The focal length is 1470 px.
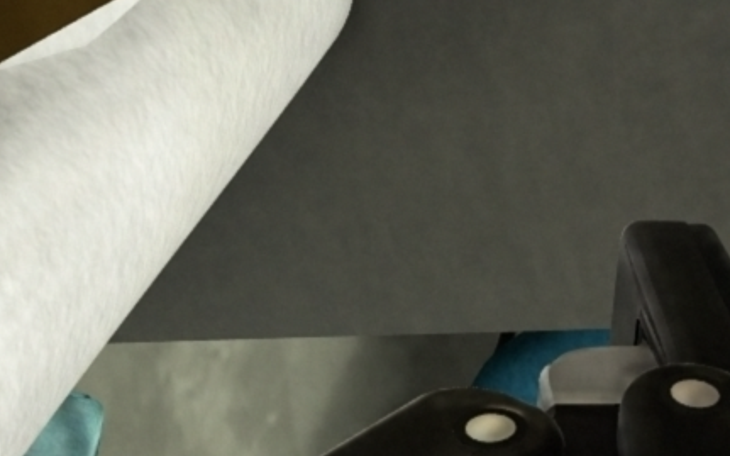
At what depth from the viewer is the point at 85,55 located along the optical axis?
33.5cm

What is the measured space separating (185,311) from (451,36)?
170 mm

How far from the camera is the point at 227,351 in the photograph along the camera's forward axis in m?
1.105

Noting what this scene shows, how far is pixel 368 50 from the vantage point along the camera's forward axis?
459 mm

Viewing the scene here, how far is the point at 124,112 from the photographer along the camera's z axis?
1.101ft

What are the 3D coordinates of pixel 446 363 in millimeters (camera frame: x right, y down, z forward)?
(81, 135, 1467)

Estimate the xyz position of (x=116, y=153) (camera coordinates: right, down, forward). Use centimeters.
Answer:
(-5.6, -1.7, 33.0)

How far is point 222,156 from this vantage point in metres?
0.375

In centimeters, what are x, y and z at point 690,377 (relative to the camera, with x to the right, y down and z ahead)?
(2.8, 1.3, 12.7)

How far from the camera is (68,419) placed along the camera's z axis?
752 millimetres

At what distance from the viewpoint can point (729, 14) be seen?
0.412 meters

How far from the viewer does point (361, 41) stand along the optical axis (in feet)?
1.504

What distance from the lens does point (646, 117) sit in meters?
0.440
